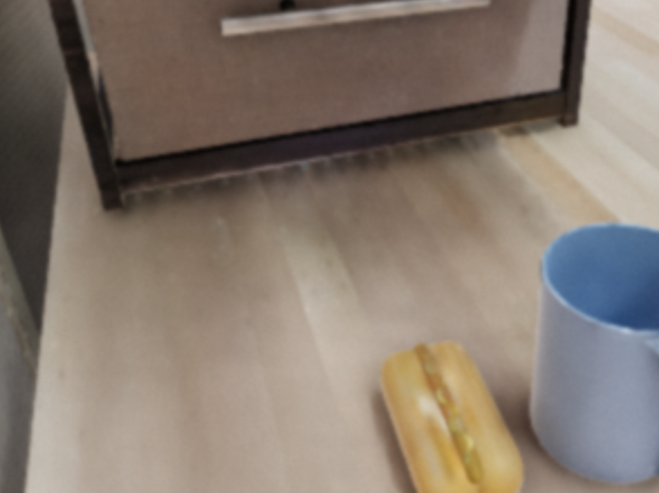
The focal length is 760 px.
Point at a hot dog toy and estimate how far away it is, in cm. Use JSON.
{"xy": [460, 467], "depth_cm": 34.2}
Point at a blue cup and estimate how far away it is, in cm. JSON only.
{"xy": [637, 366], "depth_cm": 31.9}
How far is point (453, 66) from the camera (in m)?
0.614
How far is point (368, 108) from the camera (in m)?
0.607
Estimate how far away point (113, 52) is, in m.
0.518
